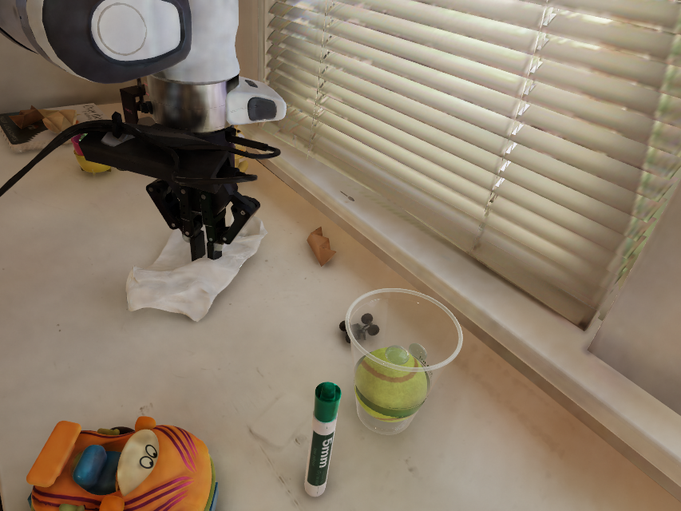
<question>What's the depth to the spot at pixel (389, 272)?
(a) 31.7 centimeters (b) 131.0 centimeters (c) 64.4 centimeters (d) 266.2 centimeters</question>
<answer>c</answer>
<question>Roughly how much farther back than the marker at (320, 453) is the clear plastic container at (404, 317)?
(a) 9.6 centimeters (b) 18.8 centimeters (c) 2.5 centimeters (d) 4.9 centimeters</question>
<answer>a</answer>
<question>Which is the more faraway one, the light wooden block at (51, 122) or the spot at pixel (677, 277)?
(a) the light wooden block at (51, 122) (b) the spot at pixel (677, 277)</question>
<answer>a</answer>
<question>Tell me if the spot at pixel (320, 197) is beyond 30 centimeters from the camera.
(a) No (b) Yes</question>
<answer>b</answer>
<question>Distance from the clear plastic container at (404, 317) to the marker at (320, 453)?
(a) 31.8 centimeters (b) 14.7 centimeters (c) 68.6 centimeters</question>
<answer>b</answer>
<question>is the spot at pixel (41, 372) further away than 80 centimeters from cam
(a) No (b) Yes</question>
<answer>a</answer>
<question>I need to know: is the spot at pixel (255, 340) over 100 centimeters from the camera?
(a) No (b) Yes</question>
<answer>a</answer>
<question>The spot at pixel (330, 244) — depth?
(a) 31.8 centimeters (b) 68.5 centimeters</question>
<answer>b</answer>
